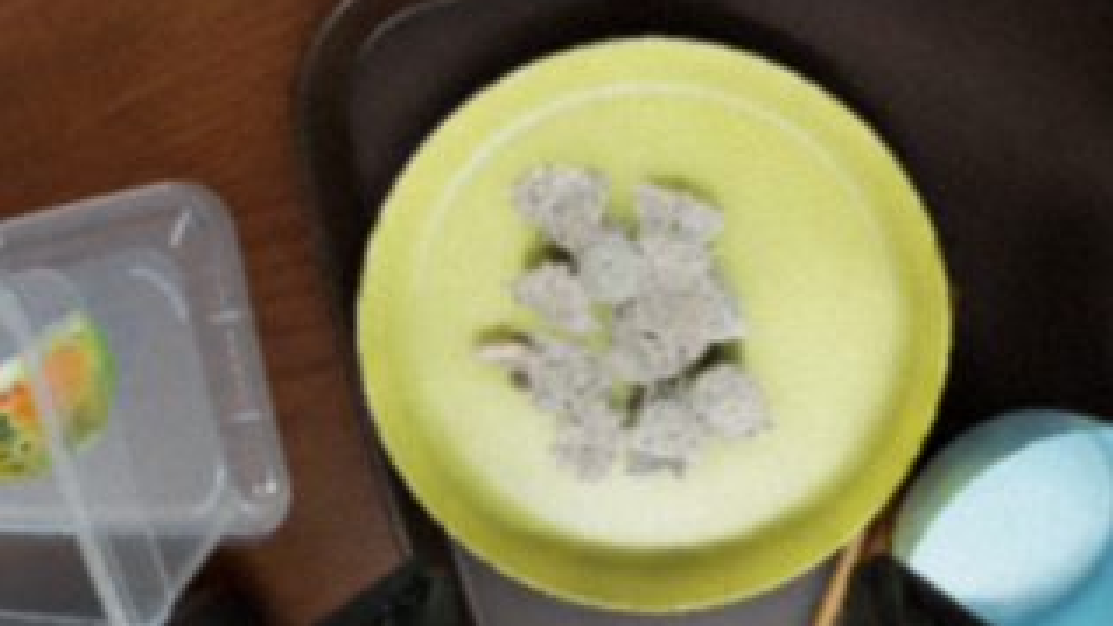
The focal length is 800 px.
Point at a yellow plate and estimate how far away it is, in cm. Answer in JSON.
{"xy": [789, 487], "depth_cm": 27.4}
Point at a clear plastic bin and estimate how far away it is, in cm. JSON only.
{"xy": [155, 491], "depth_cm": 21.5}
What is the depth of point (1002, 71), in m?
0.238
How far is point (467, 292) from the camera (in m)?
0.253
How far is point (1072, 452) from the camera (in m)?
0.274
